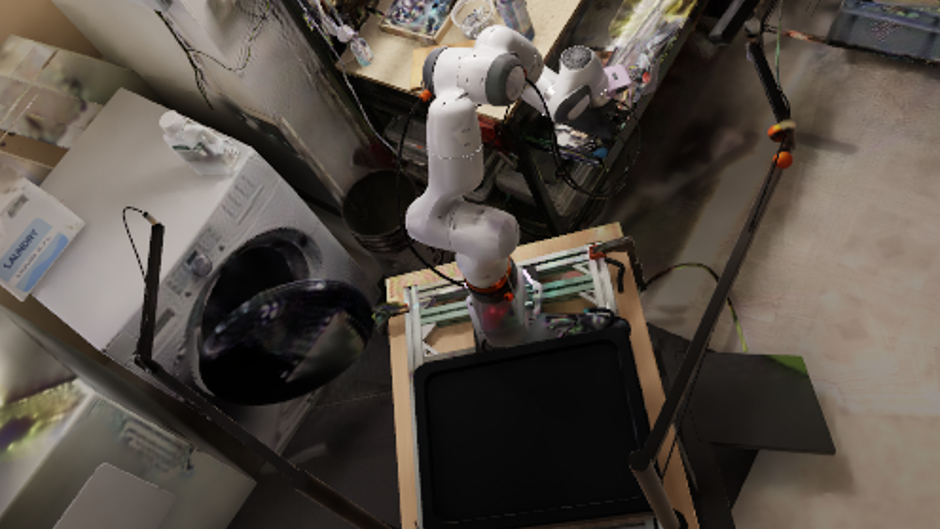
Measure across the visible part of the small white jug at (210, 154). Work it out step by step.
True size: about 23.8 cm
Endpoints: (162, 130), (238, 169)
Size in the image = sqrt((238 - 162)^2 + (169 - 130)^2) = 85 px
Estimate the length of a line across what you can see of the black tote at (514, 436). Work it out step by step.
True size: about 47.1 cm
Endpoints: (417, 449), (649, 420)
Size in the image = sqrt((649 - 417)^2 + (449 - 420)^2) = 234 px
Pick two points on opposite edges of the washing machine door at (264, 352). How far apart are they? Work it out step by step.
True size: about 52.1 cm
Endpoints: (204, 382), (369, 300)
Size in the image = sqrt((369 - 204)^2 + (382 - 300)^2) = 184 px
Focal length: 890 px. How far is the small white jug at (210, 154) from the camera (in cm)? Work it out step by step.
Depth = focal length * true size / size in the image = 890 * 23.8 / 85 = 249.2 cm
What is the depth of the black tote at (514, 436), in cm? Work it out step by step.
Depth = focal length * true size / size in the image = 890 * 47.1 / 234 = 179.1 cm
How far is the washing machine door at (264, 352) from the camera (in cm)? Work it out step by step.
Depth = focal length * true size / size in the image = 890 * 52.1 / 184 = 252.0 cm
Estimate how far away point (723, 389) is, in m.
2.488
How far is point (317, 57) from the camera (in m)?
2.659
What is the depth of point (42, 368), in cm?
249.4
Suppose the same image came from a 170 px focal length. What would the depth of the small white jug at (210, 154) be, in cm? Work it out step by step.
Depth = focal length * true size / size in the image = 170 * 23.8 / 85 = 47.6 cm
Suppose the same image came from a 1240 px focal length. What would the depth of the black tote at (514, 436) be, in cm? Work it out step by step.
Depth = focal length * true size / size in the image = 1240 * 47.1 / 234 = 249.6 cm
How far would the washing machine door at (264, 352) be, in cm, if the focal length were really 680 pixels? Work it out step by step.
Depth = focal length * true size / size in the image = 680 * 52.1 / 184 = 192.5 cm
